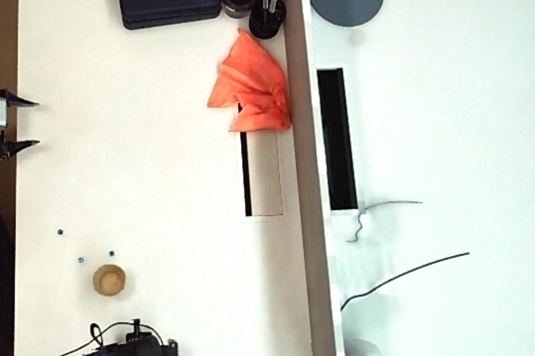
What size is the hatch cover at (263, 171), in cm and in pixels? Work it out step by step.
Physical size ≈ 21.7 cm
Opposite edges: (261, 130), (266, 214)
Size in pixels = √((266 − 261)² + (214 − 130)²) = 84 px
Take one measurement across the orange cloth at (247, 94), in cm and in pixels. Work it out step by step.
Physical size ≈ 26.9 cm
Opposite edges: (246, 32), (249, 131)
Size in pixels = √((249 − 246)² + (131 − 32)²) = 99 px
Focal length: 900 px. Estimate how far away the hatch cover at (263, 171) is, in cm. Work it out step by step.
Distance from the camera = focal length × physical size ÷ size in pixels = 900 × 21.7 ÷ 84 = 232.5 cm
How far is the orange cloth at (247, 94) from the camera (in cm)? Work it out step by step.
Distance from the camera = focal length × physical size ÷ size in pixels = 900 × 26.9 ÷ 99 = 244.5 cm
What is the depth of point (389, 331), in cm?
215.5
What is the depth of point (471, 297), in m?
2.193
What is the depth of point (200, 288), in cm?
215.9
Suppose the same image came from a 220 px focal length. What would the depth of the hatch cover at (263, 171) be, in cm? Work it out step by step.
Distance from the camera = focal length × physical size ÷ size in pixels = 220 × 21.7 ÷ 84 = 56.8 cm
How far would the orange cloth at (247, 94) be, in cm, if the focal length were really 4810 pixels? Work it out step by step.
Distance from the camera = focal length × physical size ÷ size in pixels = 4810 × 26.9 ÷ 99 = 1307.0 cm
